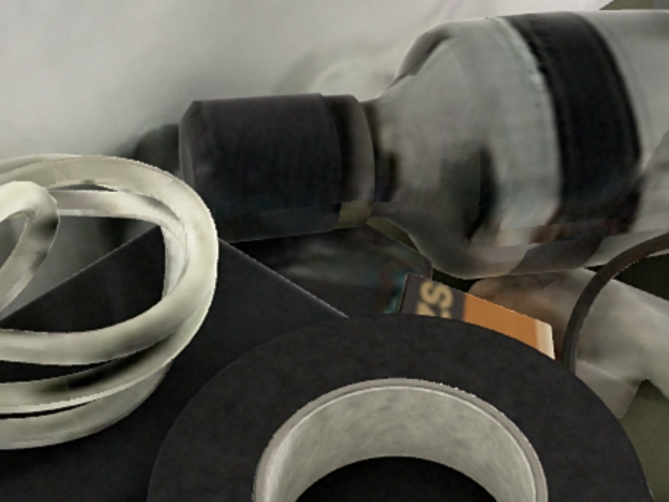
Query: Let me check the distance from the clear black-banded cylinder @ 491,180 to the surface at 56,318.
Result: 10.8 centimeters.
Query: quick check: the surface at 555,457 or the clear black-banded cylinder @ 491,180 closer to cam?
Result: The surface at 555,457.
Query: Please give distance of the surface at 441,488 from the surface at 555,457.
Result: 2.7 centimeters.
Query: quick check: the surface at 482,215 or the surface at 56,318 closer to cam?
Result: The surface at 56,318.
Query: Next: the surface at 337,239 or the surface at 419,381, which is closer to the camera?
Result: The surface at 419,381.
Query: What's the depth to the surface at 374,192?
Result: 27.7 centimeters.
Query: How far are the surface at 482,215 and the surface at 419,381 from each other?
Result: 9.1 centimeters.
